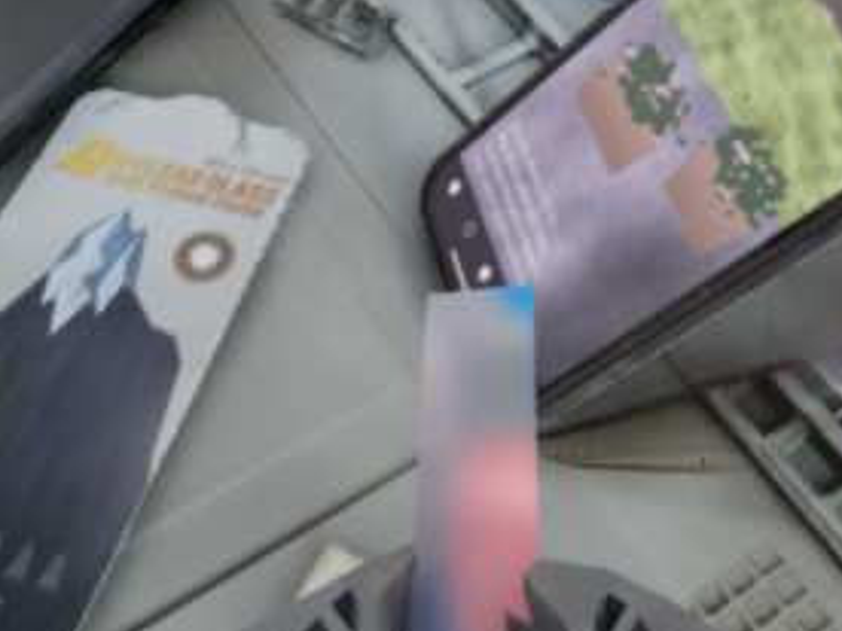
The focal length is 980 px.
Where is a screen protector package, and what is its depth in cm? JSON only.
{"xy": [178, 233], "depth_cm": 26.7}
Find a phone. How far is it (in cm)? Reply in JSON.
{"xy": [684, 92], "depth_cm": 21.6}
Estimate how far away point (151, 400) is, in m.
0.243
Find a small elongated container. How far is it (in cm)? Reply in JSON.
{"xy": [486, 513], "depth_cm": 15.0}
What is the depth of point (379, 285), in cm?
26.3
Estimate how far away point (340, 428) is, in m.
0.243
